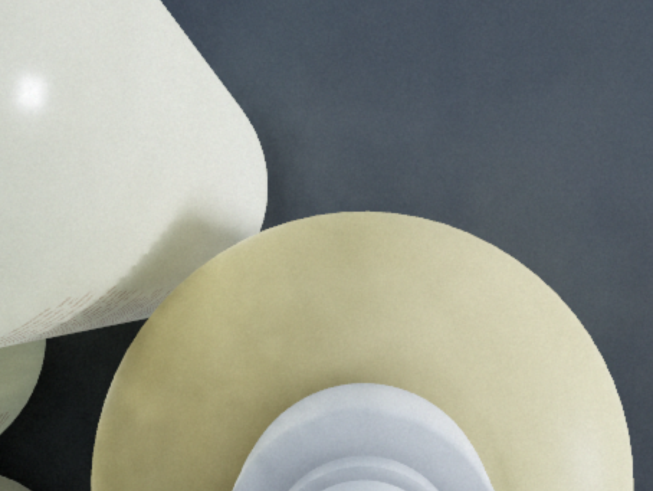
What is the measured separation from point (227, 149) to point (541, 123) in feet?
0.337

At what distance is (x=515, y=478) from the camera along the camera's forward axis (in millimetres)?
131

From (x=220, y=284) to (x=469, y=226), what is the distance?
0.128 meters

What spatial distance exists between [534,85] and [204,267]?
0.136 metres

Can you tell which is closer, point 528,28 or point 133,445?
point 133,445

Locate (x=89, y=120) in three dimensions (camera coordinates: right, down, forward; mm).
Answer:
(-22, -12, 104)

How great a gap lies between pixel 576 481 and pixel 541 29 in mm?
150

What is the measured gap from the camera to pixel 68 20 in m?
0.101

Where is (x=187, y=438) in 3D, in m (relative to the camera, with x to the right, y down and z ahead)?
(-0.016, 0.023, 0.134)

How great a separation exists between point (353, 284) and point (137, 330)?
0.443 feet

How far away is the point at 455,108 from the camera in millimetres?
260

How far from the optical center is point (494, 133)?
259 mm

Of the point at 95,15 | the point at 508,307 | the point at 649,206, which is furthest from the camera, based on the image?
the point at 649,206

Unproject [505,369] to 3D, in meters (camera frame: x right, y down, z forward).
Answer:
(0.021, 0.015, 0.133)

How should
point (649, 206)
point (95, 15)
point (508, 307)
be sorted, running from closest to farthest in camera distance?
point (95, 15) → point (508, 307) → point (649, 206)

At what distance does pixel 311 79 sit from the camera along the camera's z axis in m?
0.261

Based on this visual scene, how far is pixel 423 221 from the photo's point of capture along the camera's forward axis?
0.147 m

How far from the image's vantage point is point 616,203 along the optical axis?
25.8cm

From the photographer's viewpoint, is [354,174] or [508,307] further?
[354,174]

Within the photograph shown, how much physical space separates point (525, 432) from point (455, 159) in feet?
0.442

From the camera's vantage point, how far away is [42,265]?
0.352ft

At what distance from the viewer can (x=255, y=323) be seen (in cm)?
13.5

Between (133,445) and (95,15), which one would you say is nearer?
(95,15)
